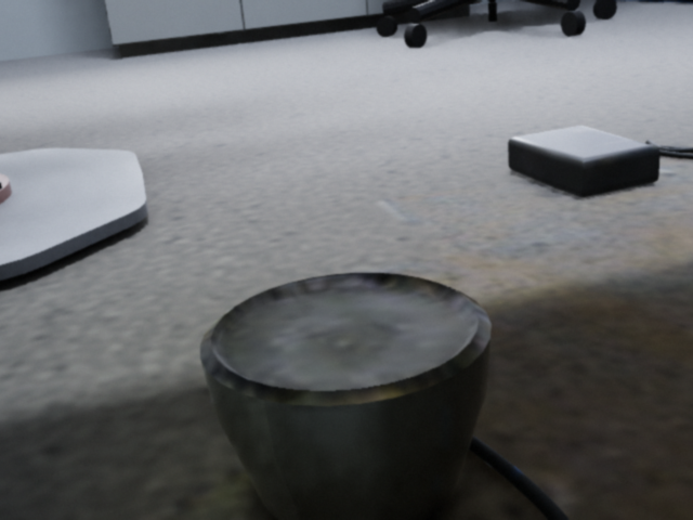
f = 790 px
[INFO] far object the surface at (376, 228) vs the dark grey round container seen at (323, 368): The surface at (376, 228)
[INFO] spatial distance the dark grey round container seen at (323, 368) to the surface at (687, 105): 87.4 cm
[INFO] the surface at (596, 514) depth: 31.3 cm
